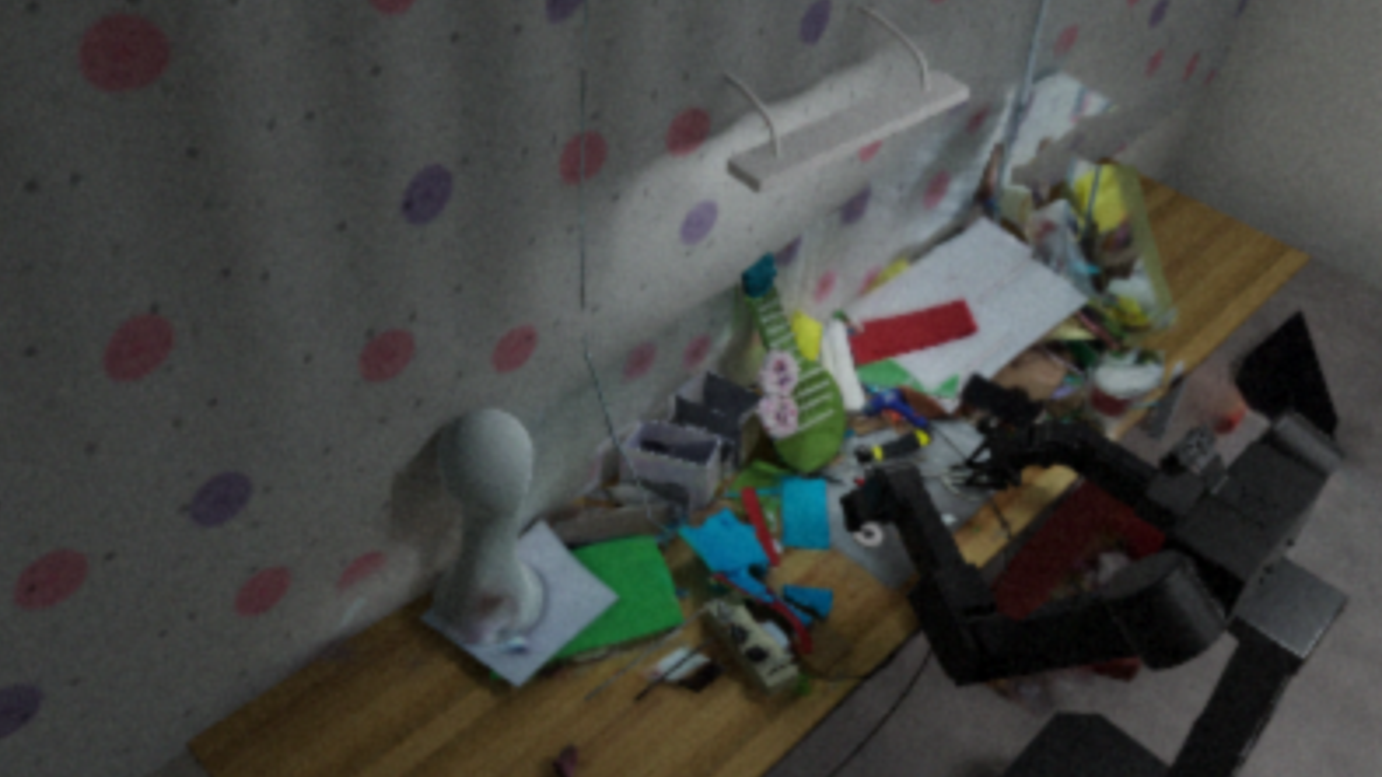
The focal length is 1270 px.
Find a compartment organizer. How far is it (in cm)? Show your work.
Pixel: (680, 474)
Opposite edges: (651, 492), (735, 385)
Size in pixels = √((735 − 651)² + (492 − 385)²) = 136 px
Real size ≈ 26.8 cm
Distance = focal length × real size ÷ size in pixels = 1270 × 26.8 ÷ 136 = 250.3 cm
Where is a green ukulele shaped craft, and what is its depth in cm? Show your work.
Pixel: (785, 404)
Opposite edges: (743, 298), (825, 461)
Size in pixels = √((825 − 743)² + (461 − 298)²) = 182 px
Real size ≈ 35.7 cm
Distance = focal length × real size ÷ size in pixels = 1270 × 35.7 ÷ 182 = 249.1 cm
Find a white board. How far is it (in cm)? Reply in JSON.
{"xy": [991, 253], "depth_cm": 282.1}
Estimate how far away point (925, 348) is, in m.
2.651
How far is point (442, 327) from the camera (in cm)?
185.8
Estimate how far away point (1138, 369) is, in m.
2.598
